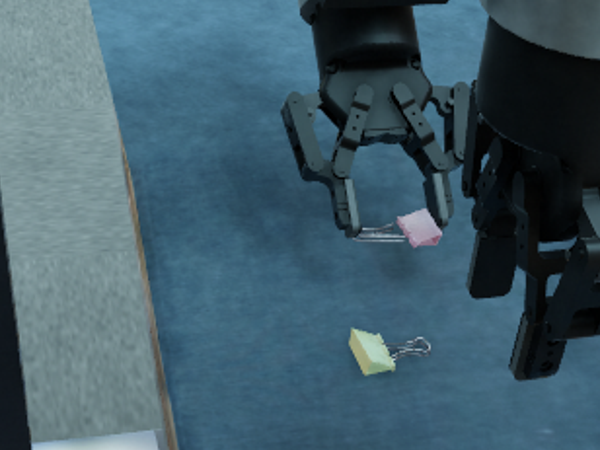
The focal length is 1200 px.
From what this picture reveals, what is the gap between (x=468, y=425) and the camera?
0.772 meters

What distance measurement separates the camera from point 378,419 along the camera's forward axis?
771 mm

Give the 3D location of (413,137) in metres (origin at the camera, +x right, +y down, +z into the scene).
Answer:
(0.082, -0.062, 0.863)

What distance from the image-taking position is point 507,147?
20.60 inches

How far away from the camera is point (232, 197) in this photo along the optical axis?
961 mm

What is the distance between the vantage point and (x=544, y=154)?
501mm

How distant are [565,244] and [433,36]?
13.48 inches

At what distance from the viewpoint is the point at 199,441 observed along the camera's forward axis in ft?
2.451

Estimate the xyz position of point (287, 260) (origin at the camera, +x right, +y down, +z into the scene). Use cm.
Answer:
(-0.9, 2.7, 90.1)

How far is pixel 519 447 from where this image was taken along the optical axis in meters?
0.758

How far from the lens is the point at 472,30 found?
4.006 feet
